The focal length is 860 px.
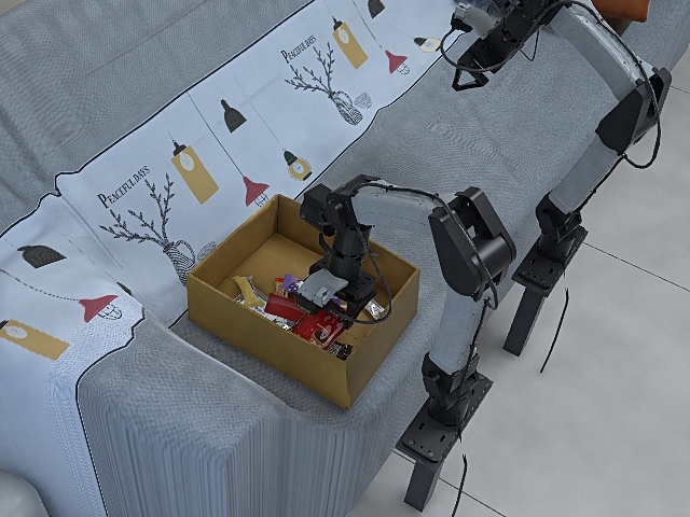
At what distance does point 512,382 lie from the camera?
1931 mm

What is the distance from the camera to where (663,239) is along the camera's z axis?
2257mm

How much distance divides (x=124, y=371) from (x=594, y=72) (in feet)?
4.827

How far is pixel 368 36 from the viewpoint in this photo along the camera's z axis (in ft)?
6.775

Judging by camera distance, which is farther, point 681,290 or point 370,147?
point 681,290

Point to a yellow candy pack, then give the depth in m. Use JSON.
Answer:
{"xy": [245, 281], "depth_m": 1.552}

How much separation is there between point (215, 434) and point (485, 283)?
43.3 cm

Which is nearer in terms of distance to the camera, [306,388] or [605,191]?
[306,388]

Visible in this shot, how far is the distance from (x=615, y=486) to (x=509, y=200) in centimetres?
63.3

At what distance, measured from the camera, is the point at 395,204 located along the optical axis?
1249mm

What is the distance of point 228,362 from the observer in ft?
4.858

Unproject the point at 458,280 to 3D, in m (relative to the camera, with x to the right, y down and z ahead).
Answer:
(0.158, 0.031, 1.189)

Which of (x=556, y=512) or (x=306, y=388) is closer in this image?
(x=306, y=388)

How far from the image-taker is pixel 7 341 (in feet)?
4.243

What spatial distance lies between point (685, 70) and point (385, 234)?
5.084ft

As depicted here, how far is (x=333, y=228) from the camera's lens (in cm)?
142.9

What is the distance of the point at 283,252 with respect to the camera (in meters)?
1.641

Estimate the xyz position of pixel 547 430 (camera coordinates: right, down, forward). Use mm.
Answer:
(436, 371, 1854)
